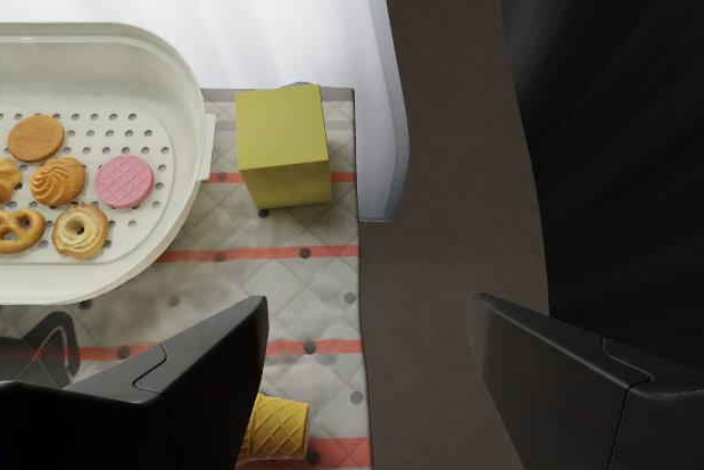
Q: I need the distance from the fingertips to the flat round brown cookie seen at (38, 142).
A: Approximately 35.1 centimetres
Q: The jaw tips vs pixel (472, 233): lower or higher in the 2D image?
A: Lower
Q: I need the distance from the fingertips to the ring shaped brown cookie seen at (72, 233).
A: Approximately 28.9 centimetres
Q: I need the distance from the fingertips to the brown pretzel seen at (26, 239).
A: Approximately 30.8 centimetres
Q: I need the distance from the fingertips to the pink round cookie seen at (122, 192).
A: Approximately 27.8 centimetres
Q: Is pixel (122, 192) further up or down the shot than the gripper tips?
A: Up
